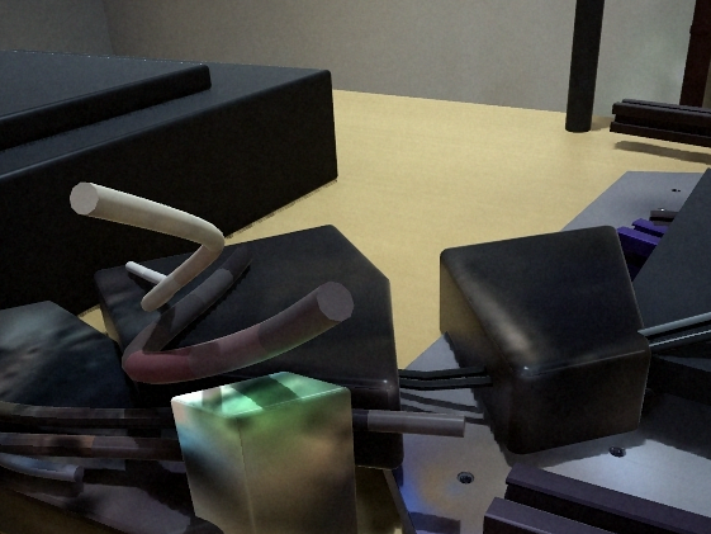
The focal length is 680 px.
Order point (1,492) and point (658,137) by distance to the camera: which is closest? Point (1,492) sits closer.
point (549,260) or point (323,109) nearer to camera Point (549,260).
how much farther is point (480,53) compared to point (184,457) The gap is 157.2 cm.
